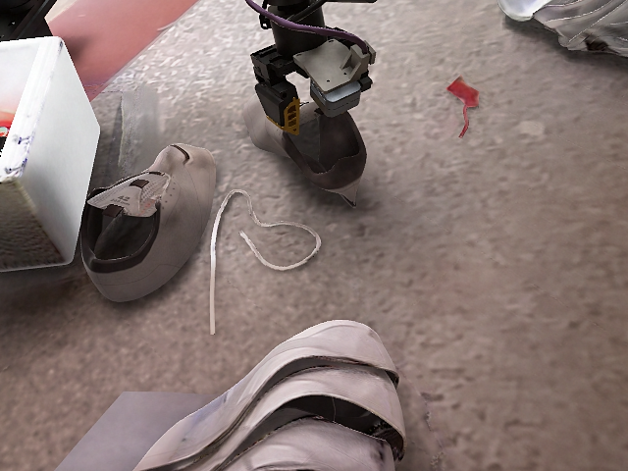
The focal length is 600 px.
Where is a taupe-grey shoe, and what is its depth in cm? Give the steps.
Pixel: (175, 182)
Endpoints: (128, 176), (181, 267)
Apparent span = sqrt((181 - 128)^2 + (267 - 176)^2) = 105 px
Real span ≈ 12.7 cm
Depth = focal length * real span / apparent span = 600 * 12.7 / 105 = 72.6 cm
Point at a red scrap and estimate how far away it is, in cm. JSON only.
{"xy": [463, 94], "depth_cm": 85.3}
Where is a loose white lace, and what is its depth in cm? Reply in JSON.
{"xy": [213, 259], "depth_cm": 70.5}
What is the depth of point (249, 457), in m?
0.454
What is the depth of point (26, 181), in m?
0.617
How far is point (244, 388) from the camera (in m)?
0.513
